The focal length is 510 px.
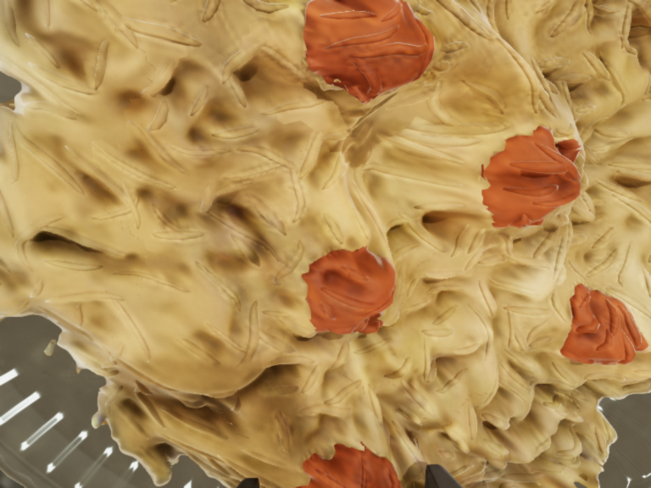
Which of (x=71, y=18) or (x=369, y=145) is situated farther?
(x=369, y=145)

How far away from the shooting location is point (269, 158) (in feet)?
0.307

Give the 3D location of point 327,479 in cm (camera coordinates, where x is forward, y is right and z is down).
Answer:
(10.1, 0.0, 4.7)

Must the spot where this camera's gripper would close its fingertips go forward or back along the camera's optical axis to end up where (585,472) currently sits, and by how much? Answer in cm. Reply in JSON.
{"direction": "forward", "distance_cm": 2.0}

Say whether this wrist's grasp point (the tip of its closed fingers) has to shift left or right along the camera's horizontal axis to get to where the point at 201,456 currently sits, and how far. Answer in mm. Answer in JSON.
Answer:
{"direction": "left", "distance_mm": 34}

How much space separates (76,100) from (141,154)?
0.050 feet

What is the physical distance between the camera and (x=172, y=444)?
0.133 m

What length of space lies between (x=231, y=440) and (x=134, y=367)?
1.04 inches

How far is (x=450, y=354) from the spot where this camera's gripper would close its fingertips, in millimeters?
38

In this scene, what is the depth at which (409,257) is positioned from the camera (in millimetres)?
109

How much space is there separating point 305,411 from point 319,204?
43 mm

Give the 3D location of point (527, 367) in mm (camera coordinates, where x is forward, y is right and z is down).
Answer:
(122, 49, 30)

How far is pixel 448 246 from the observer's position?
0.110 metres

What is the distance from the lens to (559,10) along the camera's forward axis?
0.101m

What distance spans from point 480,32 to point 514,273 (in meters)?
0.054

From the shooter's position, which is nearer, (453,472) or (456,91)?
(456,91)

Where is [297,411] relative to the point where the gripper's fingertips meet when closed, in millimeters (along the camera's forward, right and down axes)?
(0, -9, -17)

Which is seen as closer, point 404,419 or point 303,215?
point 303,215

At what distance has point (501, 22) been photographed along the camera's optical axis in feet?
0.336

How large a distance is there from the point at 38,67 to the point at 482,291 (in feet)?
0.338

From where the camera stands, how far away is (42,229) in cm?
10.5

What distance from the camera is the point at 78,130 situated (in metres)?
0.099

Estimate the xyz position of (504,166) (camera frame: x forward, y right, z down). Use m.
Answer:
(0.093, 0.033, -0.014)

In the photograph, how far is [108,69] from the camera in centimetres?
9.1
